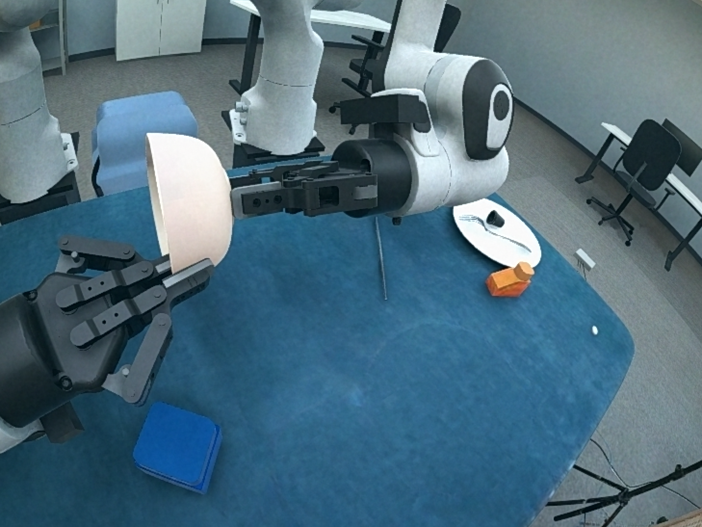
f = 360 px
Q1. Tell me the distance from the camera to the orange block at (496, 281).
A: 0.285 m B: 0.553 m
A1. B

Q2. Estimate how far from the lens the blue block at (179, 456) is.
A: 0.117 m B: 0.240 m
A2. B

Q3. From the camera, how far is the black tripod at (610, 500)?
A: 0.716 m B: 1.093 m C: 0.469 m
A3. A

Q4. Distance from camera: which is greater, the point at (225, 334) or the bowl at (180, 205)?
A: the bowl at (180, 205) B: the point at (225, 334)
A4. B

